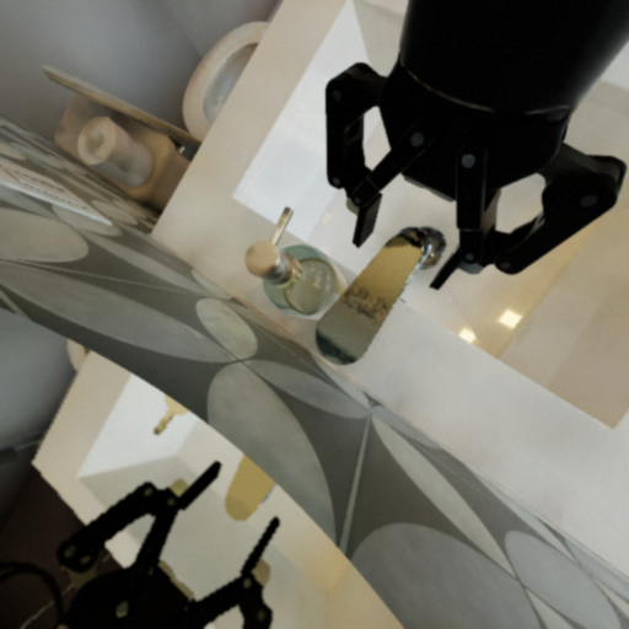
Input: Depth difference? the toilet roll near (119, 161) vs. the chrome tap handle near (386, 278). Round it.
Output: 42 centimetres
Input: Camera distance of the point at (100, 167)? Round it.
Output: 63 centimetres
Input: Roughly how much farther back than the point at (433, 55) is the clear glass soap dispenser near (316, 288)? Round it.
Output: 17 centimetres
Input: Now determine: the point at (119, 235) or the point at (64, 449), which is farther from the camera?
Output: the point at (119, 235)
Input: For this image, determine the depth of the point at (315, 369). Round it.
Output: 32 centimetres
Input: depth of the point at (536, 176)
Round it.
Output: 43 centimetres
